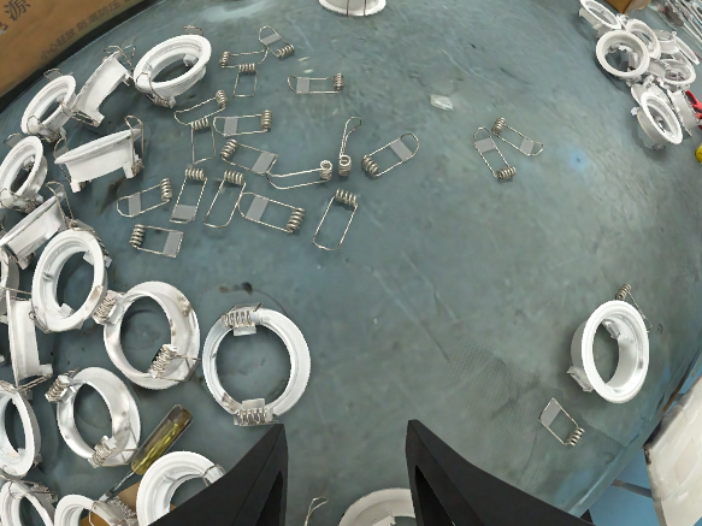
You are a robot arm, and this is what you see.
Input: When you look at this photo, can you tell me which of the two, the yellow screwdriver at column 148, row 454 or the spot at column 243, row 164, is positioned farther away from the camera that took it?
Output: spot at column 243, row 164
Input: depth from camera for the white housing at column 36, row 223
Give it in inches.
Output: 6.2
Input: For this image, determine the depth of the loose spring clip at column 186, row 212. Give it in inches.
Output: 7.8
